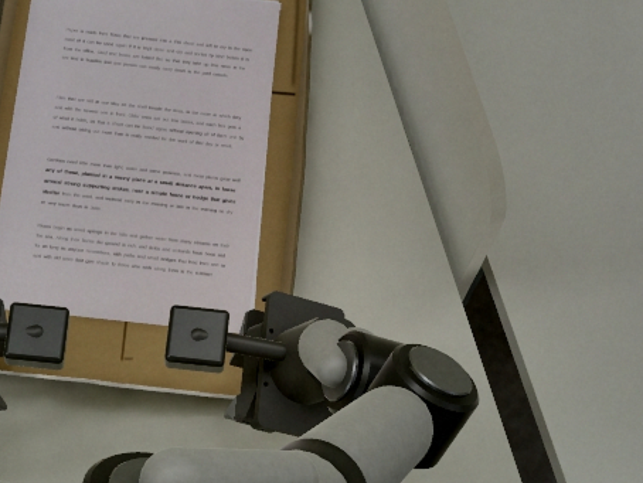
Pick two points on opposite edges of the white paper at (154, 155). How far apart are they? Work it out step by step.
Actual size ~ 21.1 cm
Edge pixels: (8, 141), (264, 167)
Size in the image = sqrt((264 - 8)**2 + (167 - 141)**2) = 257 px
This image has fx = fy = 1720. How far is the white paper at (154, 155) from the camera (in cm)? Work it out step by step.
Distance = focal length * actual size / size in the image = 1720 * 21.1 / 257 = 141.2 cm
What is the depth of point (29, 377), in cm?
136.1
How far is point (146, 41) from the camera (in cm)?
145.3
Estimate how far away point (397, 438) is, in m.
1.013
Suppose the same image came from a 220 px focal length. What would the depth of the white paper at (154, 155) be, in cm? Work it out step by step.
Distance = focal length * actual size / size in the image = 220 * 21.1 / 257 = 18.1 cm
